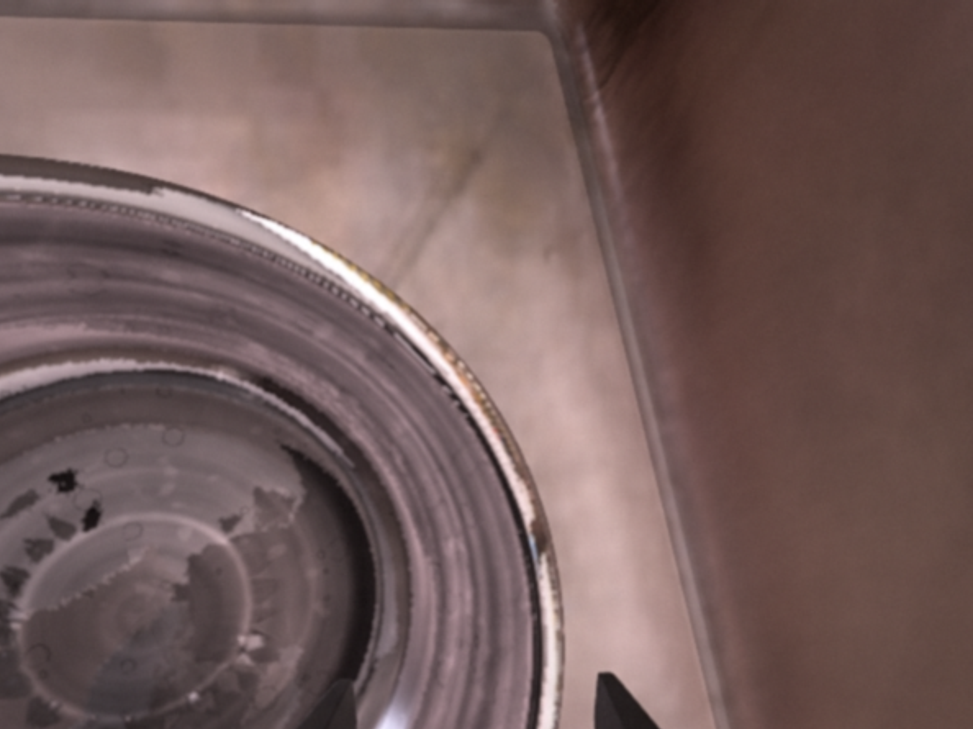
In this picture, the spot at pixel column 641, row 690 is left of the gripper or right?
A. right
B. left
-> A
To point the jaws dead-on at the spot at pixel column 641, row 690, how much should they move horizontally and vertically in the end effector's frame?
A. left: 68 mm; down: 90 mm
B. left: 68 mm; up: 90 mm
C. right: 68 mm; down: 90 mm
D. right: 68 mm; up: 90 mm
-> C
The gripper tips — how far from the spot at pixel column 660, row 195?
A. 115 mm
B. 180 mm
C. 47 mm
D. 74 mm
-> B
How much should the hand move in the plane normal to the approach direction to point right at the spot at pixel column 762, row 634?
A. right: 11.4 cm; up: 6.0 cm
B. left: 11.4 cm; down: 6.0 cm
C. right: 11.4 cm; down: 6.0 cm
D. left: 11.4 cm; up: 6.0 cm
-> C
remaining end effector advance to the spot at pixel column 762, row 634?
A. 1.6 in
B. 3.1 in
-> B
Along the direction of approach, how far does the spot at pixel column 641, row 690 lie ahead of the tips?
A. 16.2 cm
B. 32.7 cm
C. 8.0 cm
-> C
